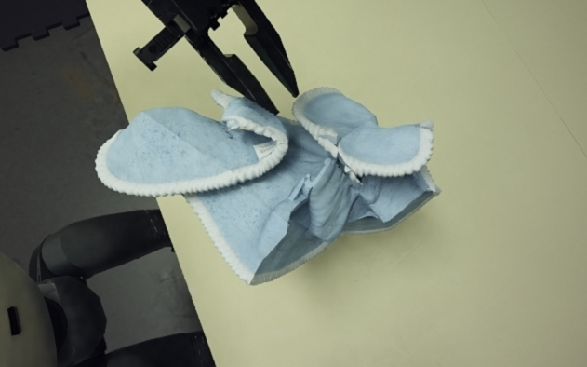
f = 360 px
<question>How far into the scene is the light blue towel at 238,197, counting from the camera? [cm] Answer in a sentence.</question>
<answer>It's about 27.4 cm away.</answer>
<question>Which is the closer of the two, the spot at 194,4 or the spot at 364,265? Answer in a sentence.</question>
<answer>I'd say the spot at 194,4.</answer>
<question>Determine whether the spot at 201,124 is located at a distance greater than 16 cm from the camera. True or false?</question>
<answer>true</answer>
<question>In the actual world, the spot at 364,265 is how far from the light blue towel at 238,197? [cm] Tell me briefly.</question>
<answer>Straight line: 27.5 cm.</answer>
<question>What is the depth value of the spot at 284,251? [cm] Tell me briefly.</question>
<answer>Approximately 29.9 cm.</answer>
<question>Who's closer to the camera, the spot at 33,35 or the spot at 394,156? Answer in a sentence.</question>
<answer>I'd say the spot at 394,156.</answer>
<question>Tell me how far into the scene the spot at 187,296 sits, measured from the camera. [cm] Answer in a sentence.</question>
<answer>It's roughly 121.5 cm from the lens.</answer>
